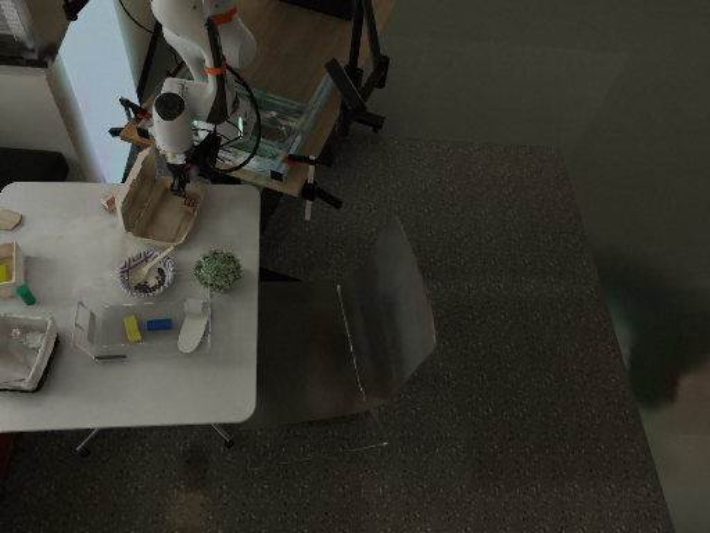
The z-distance from the camera to the beige takeaway container near x=153, y=221 is 169 centimetres.
The z-distance from the camera to point x=565, y=256 is 272 centimetres.
The z-distance from the camera to the green potted plant near x=214, y=261 is 152 centimetres.
The z-distance from the camera to point x=208, y=113 is 141 centimetres.
The z-distance from the camera to the lined basket near x=38, y=324 is 141 centimetres.
The z-distance from the camera to the patterned bowl near x=139, y=260 is 160 centimetres.
Measured from the camera, the clear plastic bin near x=94, y=333 is 147 centimetres away.
Of point x=605, y=494 and point x=171, y=7, the more distant from the viewpoint is point x=605, y=494.
